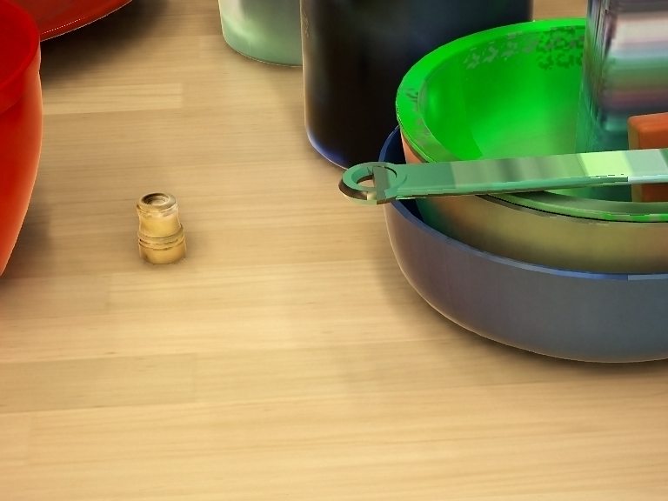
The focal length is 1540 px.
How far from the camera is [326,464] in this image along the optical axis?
1.453ft

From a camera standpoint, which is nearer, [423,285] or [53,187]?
[423,285]

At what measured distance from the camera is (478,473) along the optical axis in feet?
1.437

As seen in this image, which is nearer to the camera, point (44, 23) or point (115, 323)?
point (115, 323)

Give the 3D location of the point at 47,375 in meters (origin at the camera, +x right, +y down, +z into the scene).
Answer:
(-0.090, 0.039, 0.483)

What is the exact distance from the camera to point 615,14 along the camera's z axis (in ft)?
1.603

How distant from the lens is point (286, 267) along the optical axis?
1.760 feet

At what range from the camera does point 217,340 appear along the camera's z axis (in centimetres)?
49.8

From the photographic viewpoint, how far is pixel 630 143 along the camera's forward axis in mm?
487

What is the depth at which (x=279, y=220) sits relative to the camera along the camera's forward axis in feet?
1.854

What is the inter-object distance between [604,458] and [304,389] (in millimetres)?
94

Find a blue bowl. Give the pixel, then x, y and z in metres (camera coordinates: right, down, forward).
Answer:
[587, 303], at (0.075, 0.016, 0.456)

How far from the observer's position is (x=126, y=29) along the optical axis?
72.4 cm

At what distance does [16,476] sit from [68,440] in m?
0.021

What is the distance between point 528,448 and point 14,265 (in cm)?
20.0

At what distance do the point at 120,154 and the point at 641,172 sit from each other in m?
0.242

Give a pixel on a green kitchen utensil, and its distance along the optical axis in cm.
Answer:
(562, 168), 45.0 cm

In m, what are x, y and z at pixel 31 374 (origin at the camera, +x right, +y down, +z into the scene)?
(-0.095, 0.039, 0.484)
